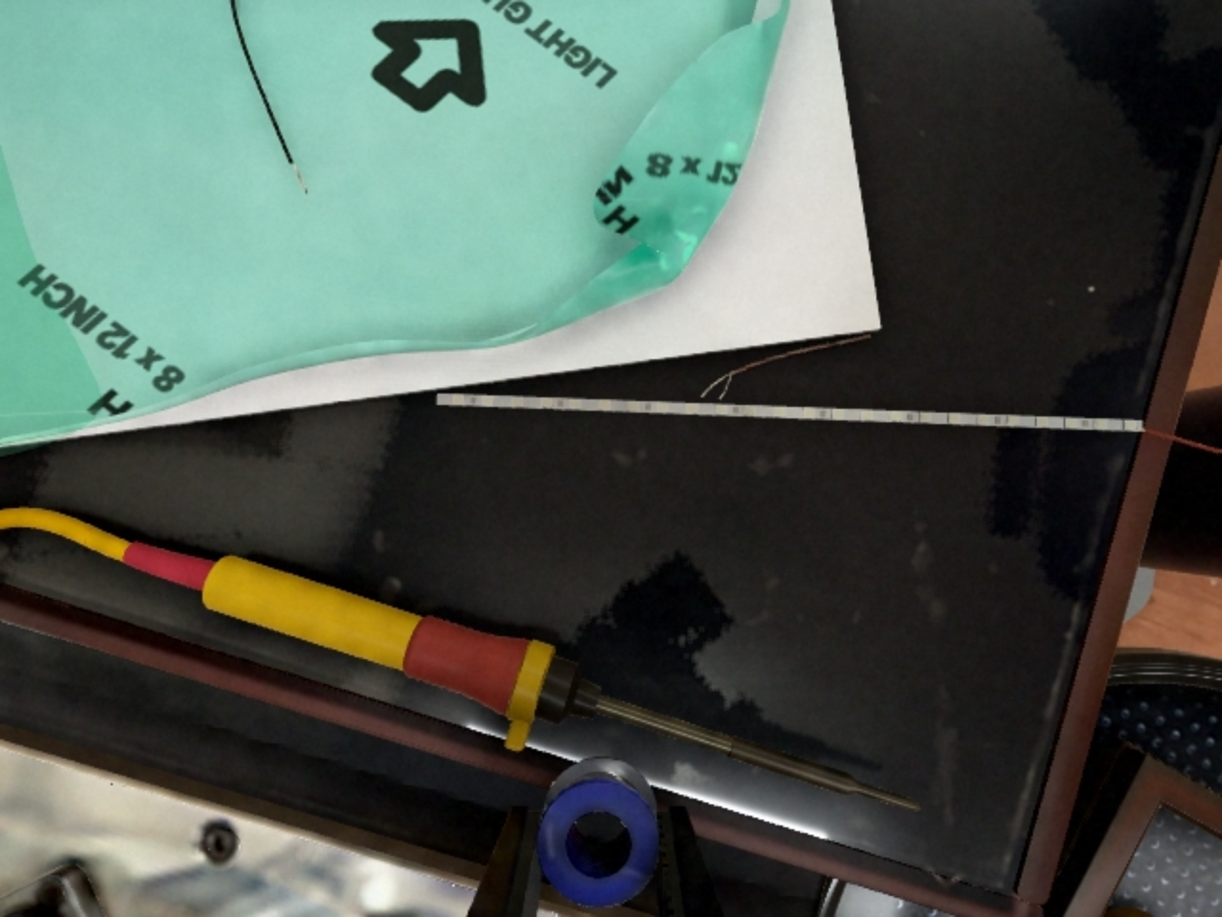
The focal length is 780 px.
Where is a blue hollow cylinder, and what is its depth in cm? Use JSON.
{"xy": [583, 883], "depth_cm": 18.7}
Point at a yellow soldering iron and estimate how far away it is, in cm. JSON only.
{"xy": [428, 652], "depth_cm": 20.4}
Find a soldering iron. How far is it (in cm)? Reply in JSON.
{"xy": [176, 562], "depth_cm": 21.2}
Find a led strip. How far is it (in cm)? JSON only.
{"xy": [934, 415], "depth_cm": 22.4}
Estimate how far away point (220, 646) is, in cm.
22.2
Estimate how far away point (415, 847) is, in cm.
27.1
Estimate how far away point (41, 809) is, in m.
0.242
